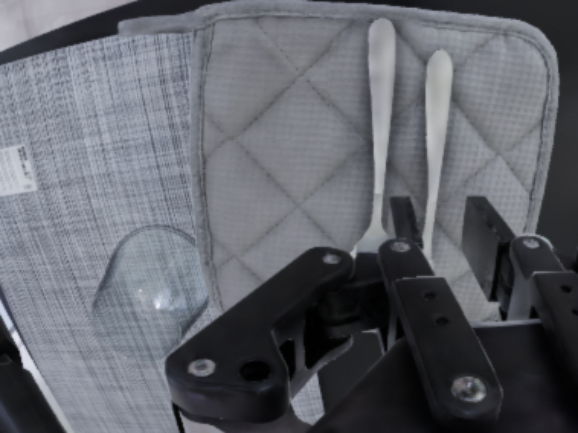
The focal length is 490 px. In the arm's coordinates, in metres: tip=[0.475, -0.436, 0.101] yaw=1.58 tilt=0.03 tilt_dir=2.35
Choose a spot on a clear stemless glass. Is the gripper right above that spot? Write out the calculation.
Clear stemless glass: at (154, 273)
Going straight down, the gripper lands at: (400, 150)
Gap right in the picture ≈ -0.164 m
Gap up in the picture ≈ -0.095 m
Picture right, in the arm's axes = (cos(yaw), sin(yaw)) = (cos(1.58), sin(1.58)) = (-0.009, 1.000)
Picture up, in the arm's axes = (-sin(yaw), cos(yaw)) = (-1.000, -0.009)
Move = gap right × picture right + gap up × picture up = -0.164 × (-0.009, 1.000) + (-0.095) × (-1.000, -0.009) = (0.096, -0.163) m
Goal = tip + move = (0.475, -0.436) + (0.096, -0.163) = (0.571, -0.599) m
Length of the move = √(0.096² + (-0.163)²) = 0.189 m
Lined up (within 0.02 m)? 0.189 ≥ 0.02, so no
